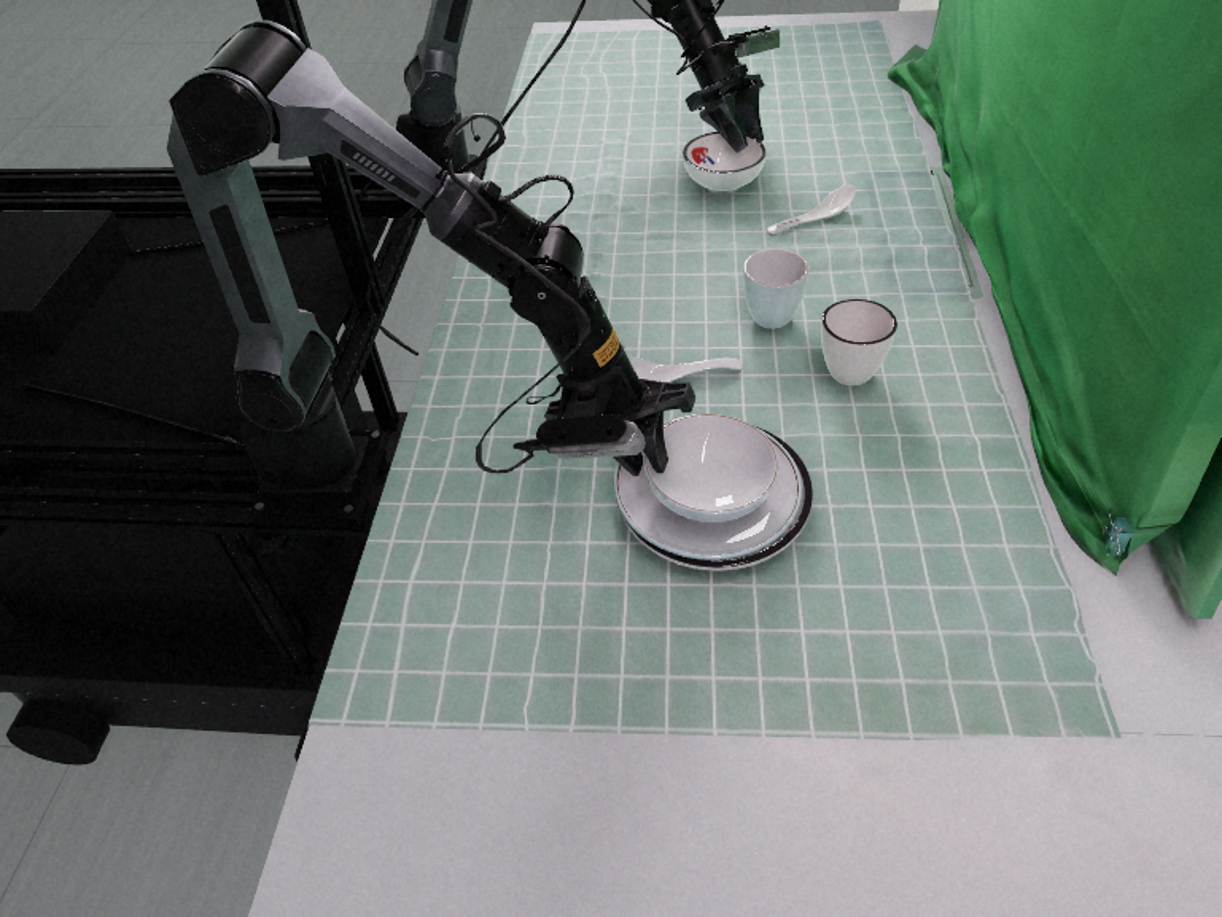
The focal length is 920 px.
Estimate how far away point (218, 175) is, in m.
0.692
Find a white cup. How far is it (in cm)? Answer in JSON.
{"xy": [860, 328], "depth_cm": 100.4}
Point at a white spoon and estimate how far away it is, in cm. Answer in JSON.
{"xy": [844, 196], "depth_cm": 122.5}
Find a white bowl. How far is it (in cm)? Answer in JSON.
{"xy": [704, 158], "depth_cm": 130.2}
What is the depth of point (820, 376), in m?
1.017
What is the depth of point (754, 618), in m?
0.811
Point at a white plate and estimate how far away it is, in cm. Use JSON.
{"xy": [805, 497], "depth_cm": 87.1}
